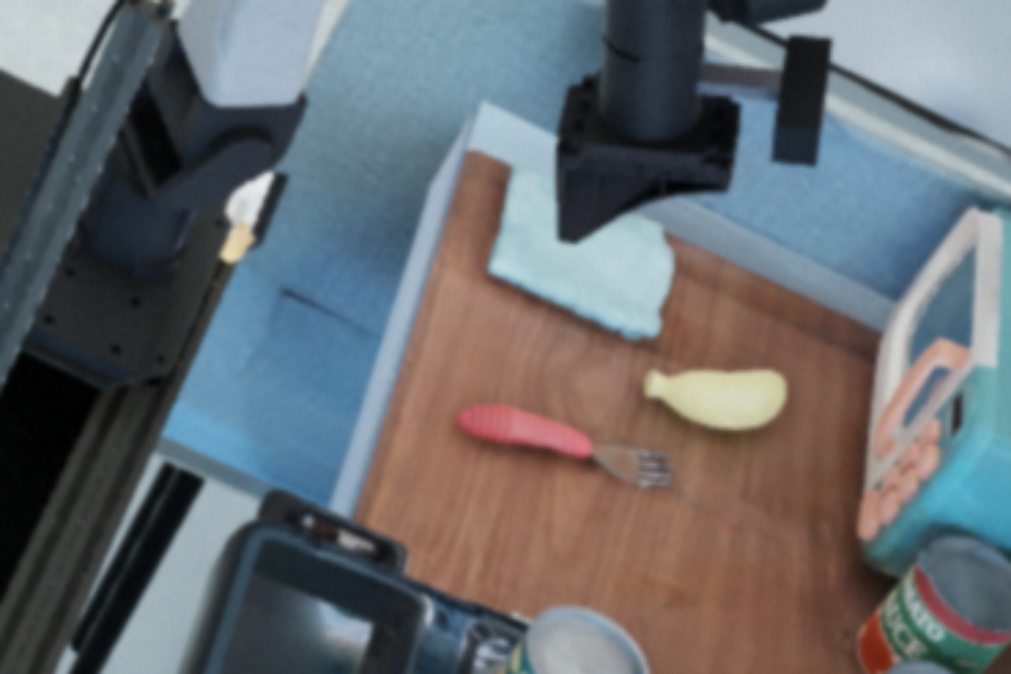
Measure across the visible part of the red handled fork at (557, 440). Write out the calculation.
True size ~ 13.5 cm
Opposite edges: (460, 411), (673, 476)
Apparent size = sqrt((673 - 460)**2 + (476 - 411)**2) = 223 px
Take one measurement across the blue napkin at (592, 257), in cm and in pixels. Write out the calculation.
True size ~ 11.3 cm
Opposite edges: (501, 216), (667, 292)
Apparent size = sqrt((667 - 501)**2 + (292 - 216)**2) = 183 px
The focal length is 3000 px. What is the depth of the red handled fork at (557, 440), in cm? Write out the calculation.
Distance from the camera = focal length * true size / apparent size = 3000 * 13.5 / 223 = 181.6 cm
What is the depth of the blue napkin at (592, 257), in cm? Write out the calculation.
Distance from the camera = focal length * true size / apparent size = 3000 * 11.3 / 183 = 185.2 cm
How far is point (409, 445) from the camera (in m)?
1.707
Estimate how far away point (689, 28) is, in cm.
167.2
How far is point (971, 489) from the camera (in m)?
1.668
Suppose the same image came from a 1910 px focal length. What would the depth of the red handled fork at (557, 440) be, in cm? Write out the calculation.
Distance from the camera = focal length * true size / apparent size = 1910 * 13.5 / 223 = 115.6 cm
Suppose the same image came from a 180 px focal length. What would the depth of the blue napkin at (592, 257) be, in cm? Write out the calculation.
Distance from the camera = focal length * true size / apparent size = 180 * 11.3 / 183 = 11.1 cm
